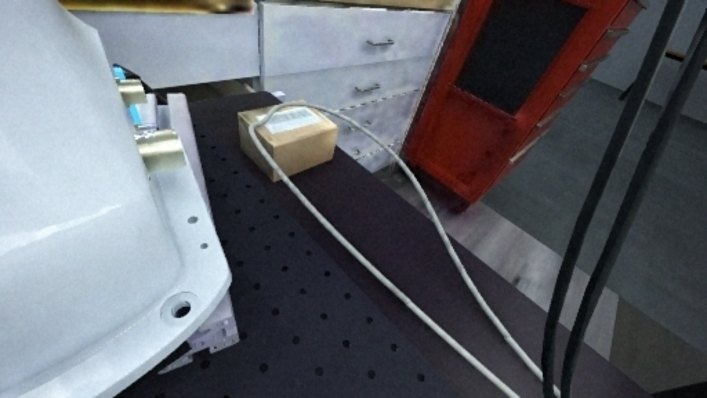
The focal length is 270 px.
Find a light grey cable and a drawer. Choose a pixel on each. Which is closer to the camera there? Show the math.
Light grey cable: pixel (292, 185), depth ≈ 25.7 cm
Drawer: pixel (380, 82), depth ≈ 95.2 cm
Depths: 25.7 < 95.2
Answer: light grey cable
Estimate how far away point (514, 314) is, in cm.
25.6
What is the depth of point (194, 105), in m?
0.384
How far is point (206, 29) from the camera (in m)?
0.497
